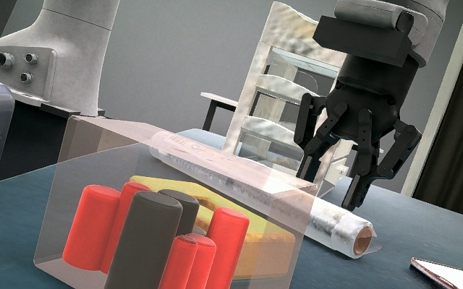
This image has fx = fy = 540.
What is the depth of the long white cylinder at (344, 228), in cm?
48.6
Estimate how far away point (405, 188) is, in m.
1.26
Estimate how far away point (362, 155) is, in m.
0.56
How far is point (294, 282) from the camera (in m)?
0.37
